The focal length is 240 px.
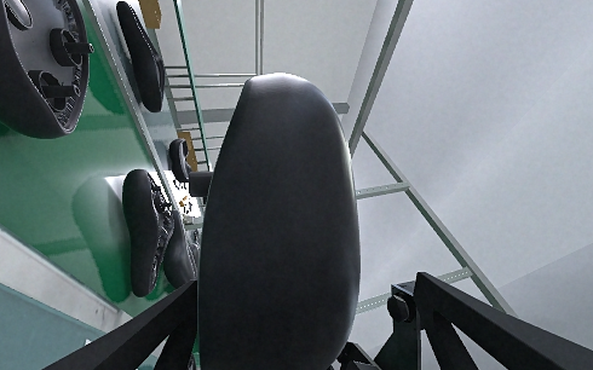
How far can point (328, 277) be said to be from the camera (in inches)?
2.59

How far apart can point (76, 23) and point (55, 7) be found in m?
0.03

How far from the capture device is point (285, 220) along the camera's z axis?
0.06 m

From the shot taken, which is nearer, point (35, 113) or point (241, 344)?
point (241, 344)

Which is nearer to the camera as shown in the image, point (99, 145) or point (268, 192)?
point (268, 192)

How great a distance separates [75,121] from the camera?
292mm

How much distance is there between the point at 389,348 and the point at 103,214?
18.49 inches

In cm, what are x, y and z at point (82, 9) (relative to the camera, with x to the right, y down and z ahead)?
(-40.6, -33.3, 46.6)

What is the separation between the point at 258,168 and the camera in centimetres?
6.8

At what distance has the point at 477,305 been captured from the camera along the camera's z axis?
0.232 feet

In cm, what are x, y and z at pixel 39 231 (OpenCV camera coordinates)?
(-28.6, 5.2, 26.8)

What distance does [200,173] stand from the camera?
0.335ft

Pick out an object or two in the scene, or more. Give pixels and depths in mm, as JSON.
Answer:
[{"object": "black bicycle seat", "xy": [151, 247], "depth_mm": 488}, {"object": "upright seat", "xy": [283, 237], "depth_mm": 62}]

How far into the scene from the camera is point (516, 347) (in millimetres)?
56

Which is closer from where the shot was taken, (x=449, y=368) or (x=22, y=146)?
(x=449, y=368)

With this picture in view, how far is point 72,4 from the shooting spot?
0.978 ft

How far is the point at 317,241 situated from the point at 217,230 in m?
0.03
